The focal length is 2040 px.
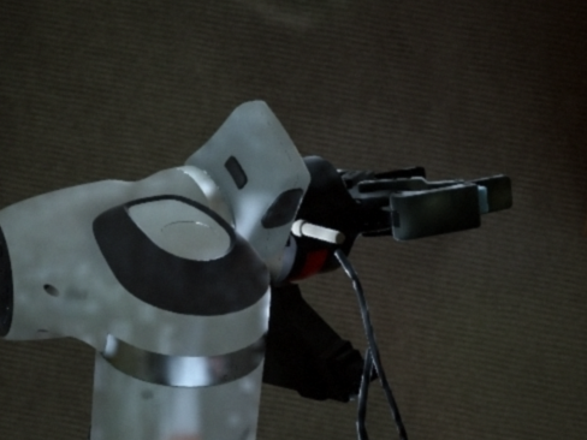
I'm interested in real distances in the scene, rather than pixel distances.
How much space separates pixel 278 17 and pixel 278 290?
97.4 cm

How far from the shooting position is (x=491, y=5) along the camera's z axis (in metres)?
2.177

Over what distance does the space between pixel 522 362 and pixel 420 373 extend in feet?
0.353

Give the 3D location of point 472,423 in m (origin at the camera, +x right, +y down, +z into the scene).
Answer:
(0.187, 0.213, 2.137)

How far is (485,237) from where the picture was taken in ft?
7.069

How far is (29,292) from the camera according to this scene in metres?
1.143

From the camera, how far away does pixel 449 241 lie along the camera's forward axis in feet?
7.077

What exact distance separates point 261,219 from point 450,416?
976mm

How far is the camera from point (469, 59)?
7.131 feet

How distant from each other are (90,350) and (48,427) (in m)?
0.093

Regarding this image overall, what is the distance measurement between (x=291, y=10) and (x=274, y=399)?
0.417 m

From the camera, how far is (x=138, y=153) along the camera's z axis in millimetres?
2189

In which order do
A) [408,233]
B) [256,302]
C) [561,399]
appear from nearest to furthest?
[256,302] → [408,233] → [561,399]

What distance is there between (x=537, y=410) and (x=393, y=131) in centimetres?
33.1

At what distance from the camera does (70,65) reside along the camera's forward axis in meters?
2.204

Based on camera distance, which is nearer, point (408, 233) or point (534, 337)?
point (408, 233)

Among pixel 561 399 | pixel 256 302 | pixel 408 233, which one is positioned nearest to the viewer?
pixel 256 302

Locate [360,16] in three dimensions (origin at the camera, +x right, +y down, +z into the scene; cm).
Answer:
(7.1, -21.8, 218.6)

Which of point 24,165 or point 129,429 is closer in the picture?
point 129,429

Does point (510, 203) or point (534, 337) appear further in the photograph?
point (534, 337)

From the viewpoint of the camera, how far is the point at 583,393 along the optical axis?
213.2 centimetres

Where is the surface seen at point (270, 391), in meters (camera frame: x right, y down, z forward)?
(-0.025, 0.181, 2.156)

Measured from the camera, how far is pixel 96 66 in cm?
220.2
